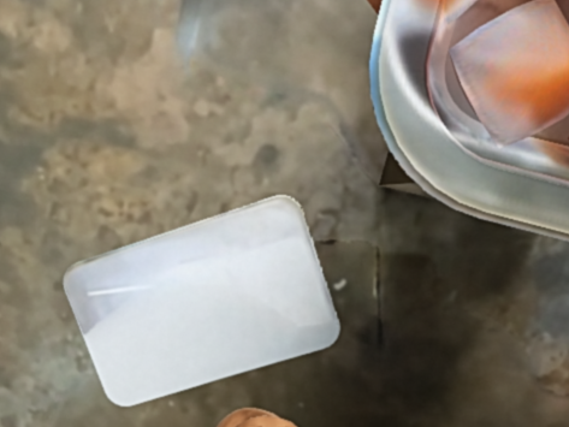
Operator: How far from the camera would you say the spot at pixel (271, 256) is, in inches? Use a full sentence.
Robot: The spot at pixel (271, 256) sits 10.5 inches from the camera.
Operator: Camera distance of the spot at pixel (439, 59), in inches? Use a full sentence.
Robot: The distance between the lens and the spot at pixel (439, 59) is 3.8 inches.
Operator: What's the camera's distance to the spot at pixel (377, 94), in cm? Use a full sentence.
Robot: The distance from the camera to the spot at pixel (377, 94) is 7.8 centimetres.
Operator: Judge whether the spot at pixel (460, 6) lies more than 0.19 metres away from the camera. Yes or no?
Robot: no
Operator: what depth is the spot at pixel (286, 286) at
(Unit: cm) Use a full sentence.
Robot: The camera is separated from the spot at pixel (286, 286) by 26.7 centimetres.
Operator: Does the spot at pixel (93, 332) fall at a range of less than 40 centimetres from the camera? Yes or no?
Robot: yes
